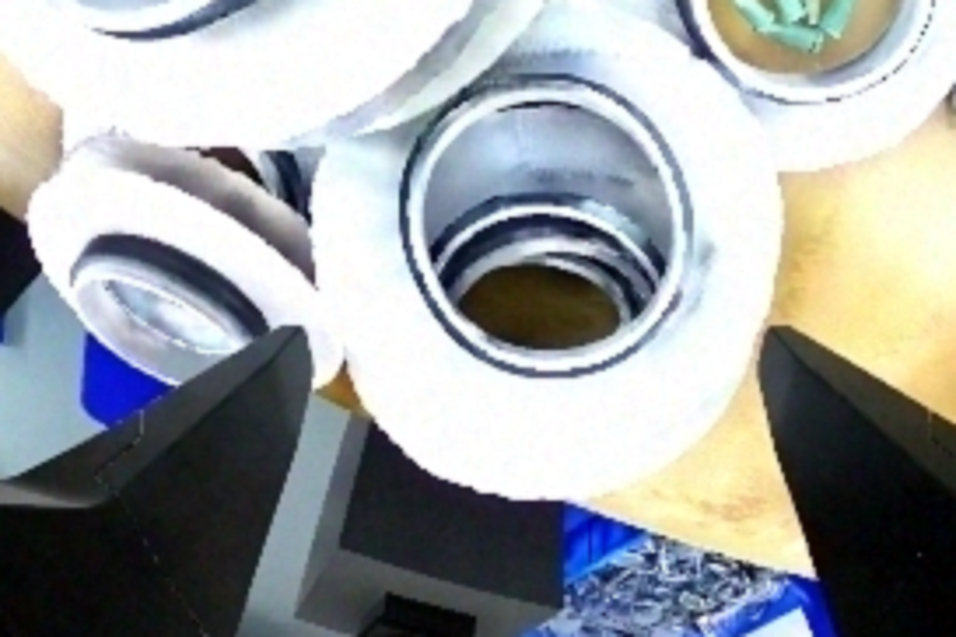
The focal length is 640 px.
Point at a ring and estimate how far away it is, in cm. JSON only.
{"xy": [351, 267], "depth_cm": 14.7}
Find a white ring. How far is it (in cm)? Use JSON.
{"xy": [145, 236], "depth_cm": 15.0}
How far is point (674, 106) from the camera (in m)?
0.146
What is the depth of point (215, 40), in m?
0.090
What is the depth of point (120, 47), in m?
0.090
